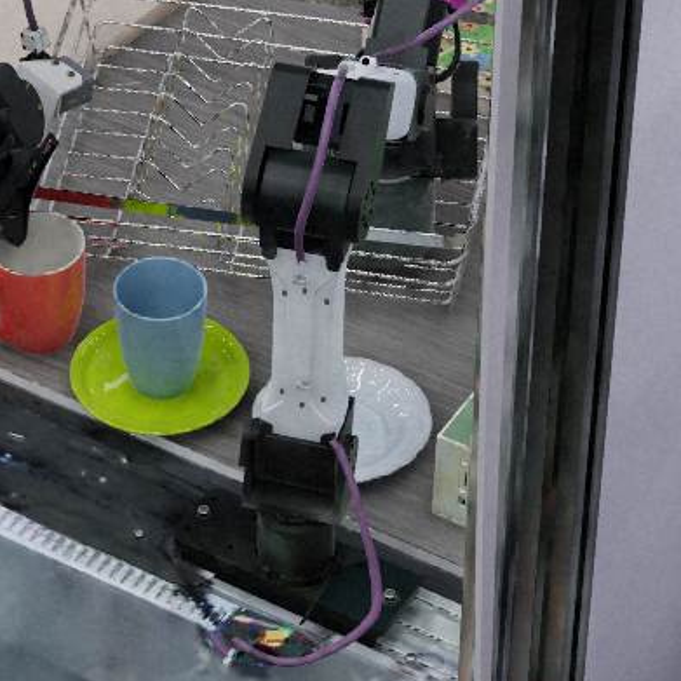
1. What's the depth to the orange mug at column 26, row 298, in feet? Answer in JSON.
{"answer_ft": 11.8}
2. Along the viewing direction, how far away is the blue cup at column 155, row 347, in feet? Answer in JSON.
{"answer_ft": 11.6}
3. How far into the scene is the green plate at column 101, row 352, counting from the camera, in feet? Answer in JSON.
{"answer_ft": 11.9}
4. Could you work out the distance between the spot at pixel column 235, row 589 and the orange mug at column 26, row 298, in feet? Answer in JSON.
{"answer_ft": 1.1}
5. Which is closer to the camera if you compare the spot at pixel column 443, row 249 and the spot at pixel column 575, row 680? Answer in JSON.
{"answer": "spot at pixel column 575, row 680"}
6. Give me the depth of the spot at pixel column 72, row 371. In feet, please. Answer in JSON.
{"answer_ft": 11.8}
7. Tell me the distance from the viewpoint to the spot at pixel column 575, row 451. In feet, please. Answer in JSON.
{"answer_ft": 9.1}
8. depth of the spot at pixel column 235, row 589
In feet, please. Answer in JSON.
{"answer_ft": 11.3}
